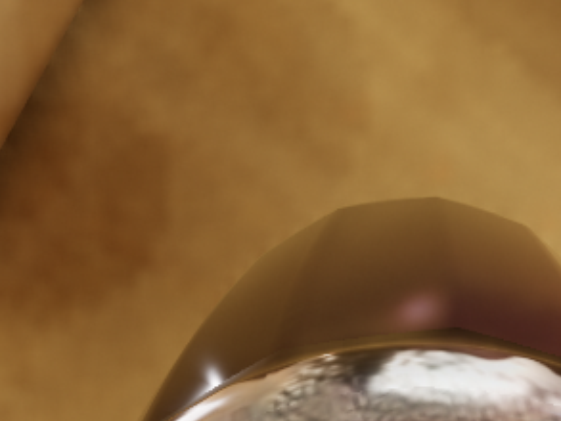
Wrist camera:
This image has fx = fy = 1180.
Can you tell if pixel 119,201 is more than 0.1 metres away from the camera?
1) No 2) Yes
2)
farther from camera: pixel 52,73 or pixel 215,324?
1) pixel 215,324 2) pixel 52,73
2)
In this picture, how far from the camera is pixel 60,134?
1) 0.150 metres 2) 0.250 metres
2)
Compare pixel 510,408 with pixel 332,142: which one is closer to the camera?
1) pixel 510,408 2) pixel 332,142
1)
Distance from pixel 510,408 to pixel 60,134?
1) 0.849 metres 2) 0.501 metres 3) 0.296 metres 4) 0.175 metres
4)
Report the depth value at pixel 246,222.
1) 0.129 metres 2) 0.251 metres
2)
Estimate the true distance between pixel 332,142 and pixel 215,324.
1) 0.056 metres 2) 0.039 metres 3) 0.115 metres 4) 0.080 metres
3)
